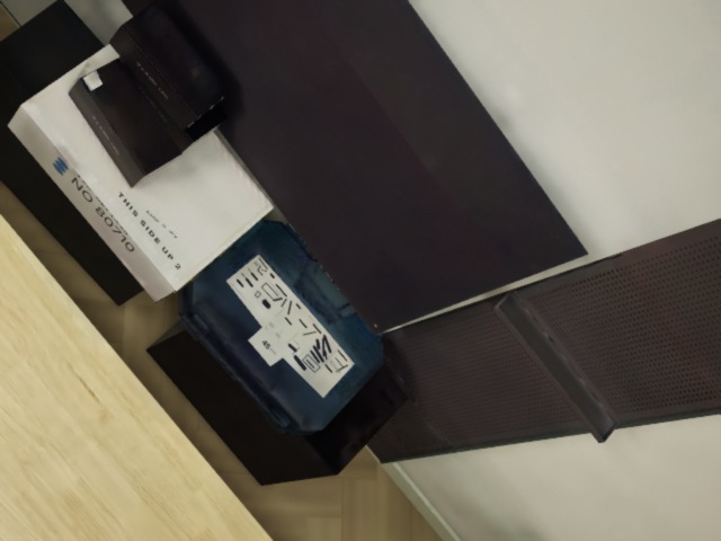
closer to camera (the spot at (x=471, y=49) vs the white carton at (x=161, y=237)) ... spot at (x=471, y=49)
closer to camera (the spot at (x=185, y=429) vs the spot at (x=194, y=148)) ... spot at (x=194, y=148)
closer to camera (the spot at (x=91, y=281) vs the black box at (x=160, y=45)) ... black box at (x=160, y=45)
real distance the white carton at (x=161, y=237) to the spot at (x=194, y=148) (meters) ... 0.2
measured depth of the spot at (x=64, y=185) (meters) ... 2.2
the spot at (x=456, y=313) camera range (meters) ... 2.2
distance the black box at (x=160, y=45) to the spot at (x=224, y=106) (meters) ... 0.2
